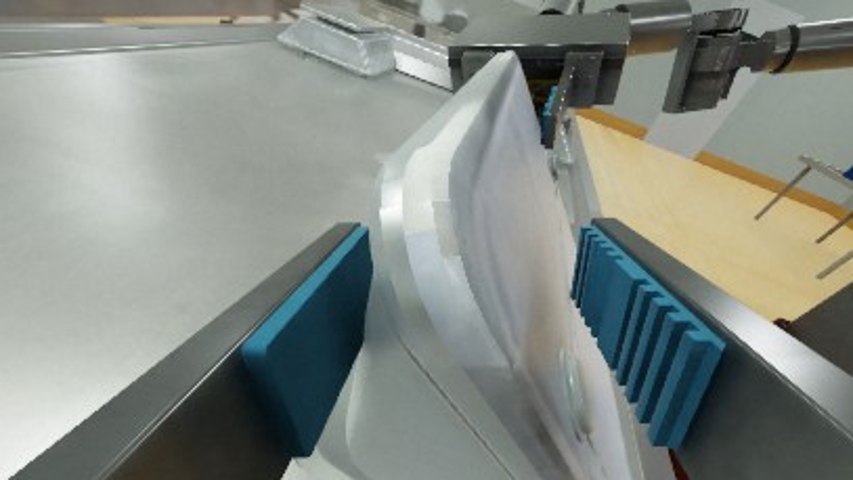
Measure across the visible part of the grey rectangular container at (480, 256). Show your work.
True span ~ 7.1 cm
Edges: (352, 391), (572, 335)
Span in the image = sqrt((572 - 352)**2 + (391 - 335)**2) = 227 px
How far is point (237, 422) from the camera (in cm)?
3.7
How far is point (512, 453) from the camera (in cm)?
6.7
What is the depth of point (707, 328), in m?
0.040
